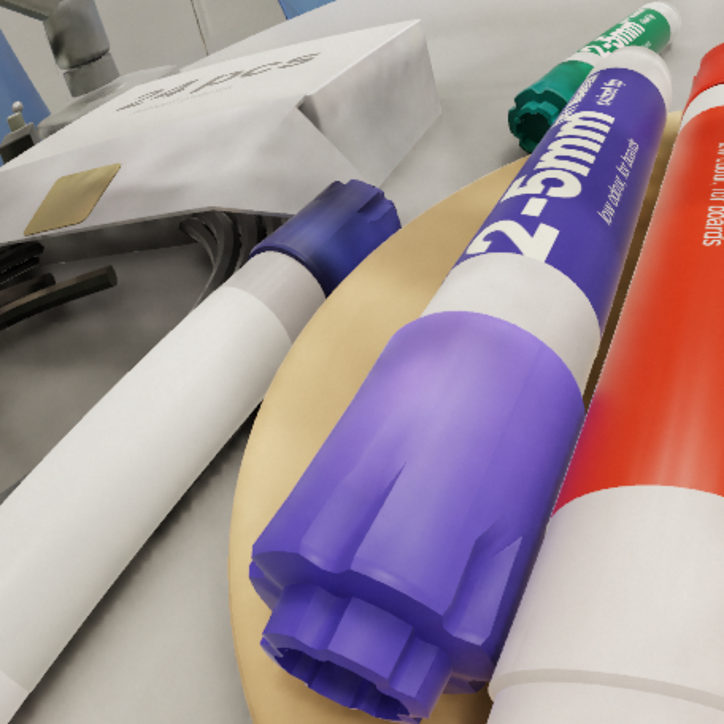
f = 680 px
**What distance separates the red marker at (585, 685) from the camera, in meters? Leave out the unit.**
0.029

**Give an estimate of the distance between the red marker at (585, 685) and the white cardboard box at (157, 175). Answer in meters. Leave out the unit.**
0.129

**What is the depth value of point (308, 232), in meters? Leave out the unit.**
0.112

**Is the white cardboard box at (157, 175) or point (615, 65) the nearer one?**
point (615, 65)

**How far does point (289, 681) lie from the point of view of this shot, in meters? Leave out the unit.**
0.053

**camera to point (318, 348) distance pls
Answer in meters. Leave out the unit.**
0.090

**Depth estimate for point (404, 499), please. Answer in meters. Leave out the unit.**
0.041

**What's the length of the vector from point (404, 499) to point (318, 348), in meters? Leave out the unit.**
0.051

